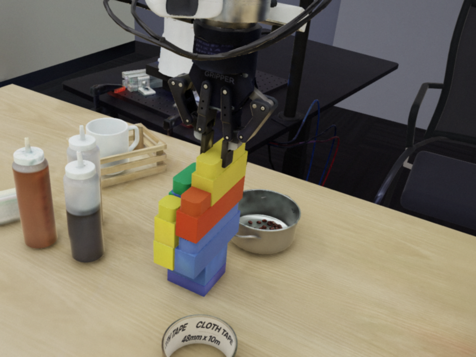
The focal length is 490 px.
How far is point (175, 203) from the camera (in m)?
0.618
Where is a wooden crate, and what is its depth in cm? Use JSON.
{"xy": [148, 166], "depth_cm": 99.0}
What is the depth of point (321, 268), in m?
0.769
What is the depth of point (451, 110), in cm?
190.8
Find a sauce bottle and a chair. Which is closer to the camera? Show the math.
Sauce bottle: at (90, 221), depth ≈ 69.7 cm
Chair: at (445, 178), depth ≈ 168.4 cm
Depths: 69.7 < 168.4
Closer: sauce bottle
